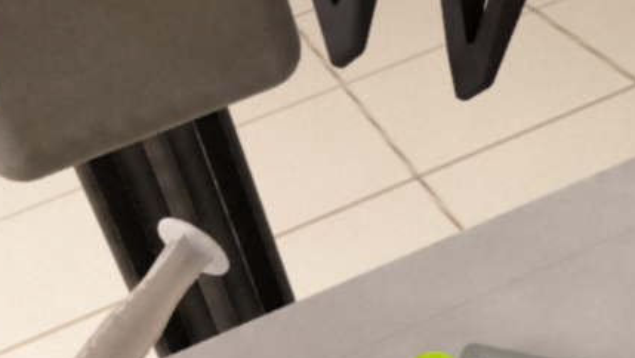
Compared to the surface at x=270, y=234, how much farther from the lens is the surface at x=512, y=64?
1.43 m

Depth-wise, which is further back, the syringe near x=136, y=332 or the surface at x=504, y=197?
the surface at x=504, y=197

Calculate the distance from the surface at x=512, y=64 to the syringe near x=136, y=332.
1.98 m

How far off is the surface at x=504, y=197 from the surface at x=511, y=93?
0.35 m

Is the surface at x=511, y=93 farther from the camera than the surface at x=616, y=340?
yes

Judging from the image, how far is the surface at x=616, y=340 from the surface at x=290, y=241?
1.42 m

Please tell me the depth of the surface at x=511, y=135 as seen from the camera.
1.96 m

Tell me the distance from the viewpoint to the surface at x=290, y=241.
1.86 m

